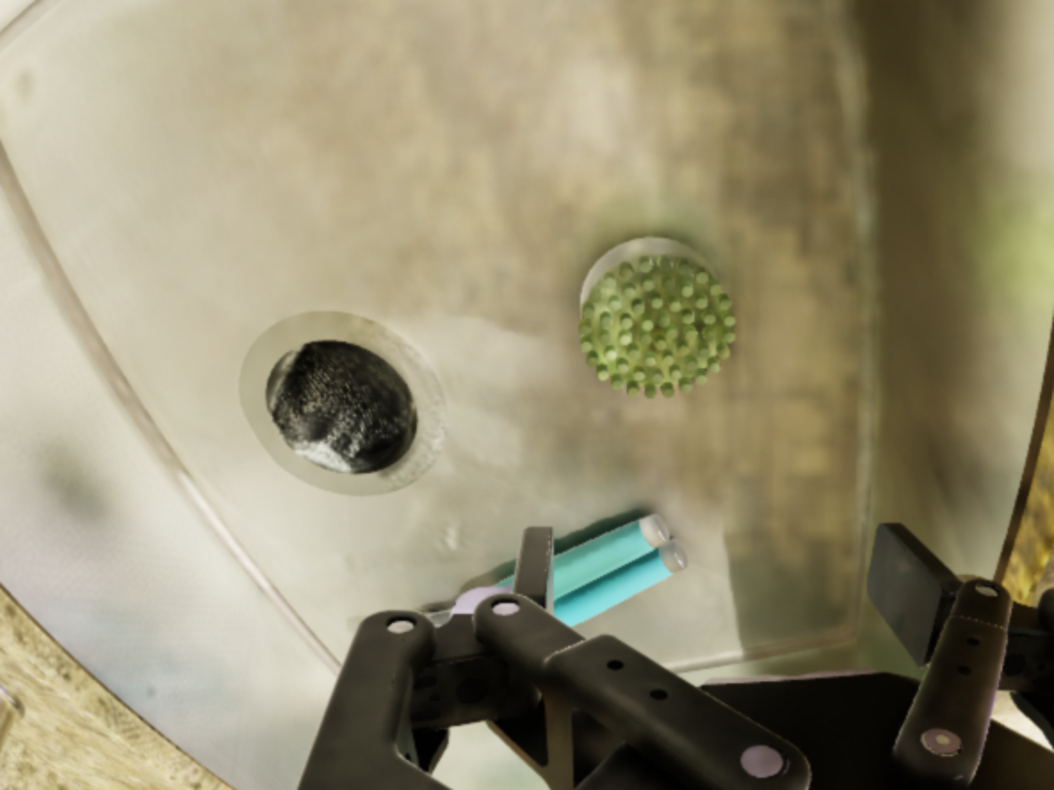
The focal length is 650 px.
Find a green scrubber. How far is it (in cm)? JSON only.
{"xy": [661, 333], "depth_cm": 25.8}
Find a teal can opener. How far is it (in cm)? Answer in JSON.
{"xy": [615, 573], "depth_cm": 37.4}
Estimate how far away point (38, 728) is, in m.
0.254
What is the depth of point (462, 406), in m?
0.320
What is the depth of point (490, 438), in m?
0.333
